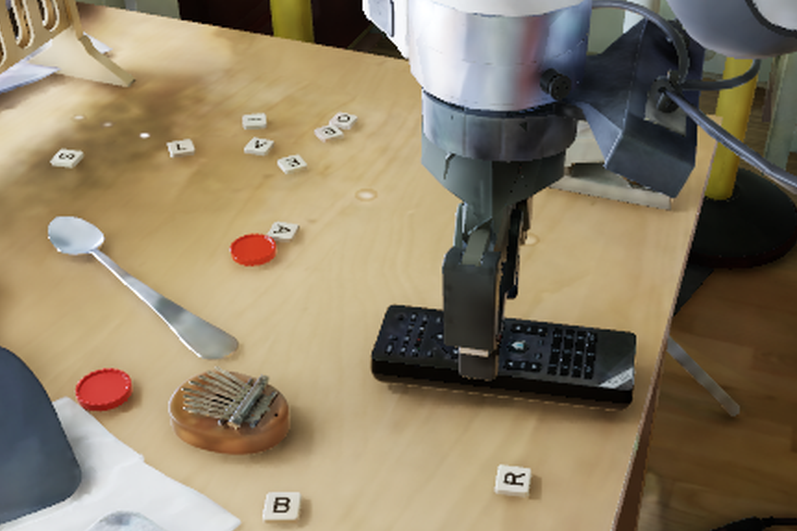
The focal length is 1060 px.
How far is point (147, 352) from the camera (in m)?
0.666
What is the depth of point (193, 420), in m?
0.600
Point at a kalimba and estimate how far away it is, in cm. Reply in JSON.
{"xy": [257, 420], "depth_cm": 60.1}
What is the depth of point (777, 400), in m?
1.738
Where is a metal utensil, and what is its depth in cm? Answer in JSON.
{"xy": [202, 343], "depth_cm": 67.1}
